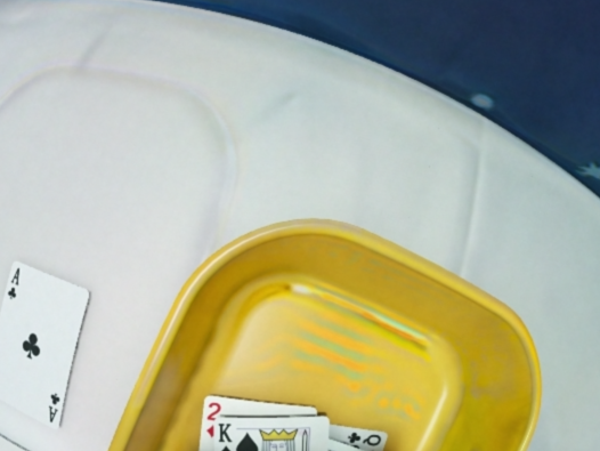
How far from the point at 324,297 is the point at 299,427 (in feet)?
0.217

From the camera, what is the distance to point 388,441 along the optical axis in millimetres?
169

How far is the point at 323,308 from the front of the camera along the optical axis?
17.8 cm

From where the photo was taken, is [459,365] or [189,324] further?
[459,365]

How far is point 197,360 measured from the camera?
6.20 inches

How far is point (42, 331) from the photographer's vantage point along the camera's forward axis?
0.156 meters

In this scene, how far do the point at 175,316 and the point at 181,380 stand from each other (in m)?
0.053

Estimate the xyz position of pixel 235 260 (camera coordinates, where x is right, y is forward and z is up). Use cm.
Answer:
(-2.3, 12.4, -1.2)

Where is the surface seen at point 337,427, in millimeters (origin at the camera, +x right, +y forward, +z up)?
(22, 165, -103)

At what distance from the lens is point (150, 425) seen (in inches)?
4.77

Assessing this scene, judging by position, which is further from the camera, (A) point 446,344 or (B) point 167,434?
(A) point 446,344

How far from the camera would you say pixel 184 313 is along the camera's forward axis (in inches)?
4.45

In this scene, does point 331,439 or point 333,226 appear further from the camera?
point 331,439

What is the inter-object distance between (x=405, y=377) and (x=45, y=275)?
20.7 centimetres

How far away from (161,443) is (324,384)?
8.9 cm

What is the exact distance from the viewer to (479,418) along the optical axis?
0.501ft

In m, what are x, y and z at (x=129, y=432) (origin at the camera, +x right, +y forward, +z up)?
(-0.059, 0.101, -0.072)

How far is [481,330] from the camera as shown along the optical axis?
0.148 m

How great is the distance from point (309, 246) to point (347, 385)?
0.084 meters

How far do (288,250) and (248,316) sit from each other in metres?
0.051

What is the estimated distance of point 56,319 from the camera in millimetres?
159
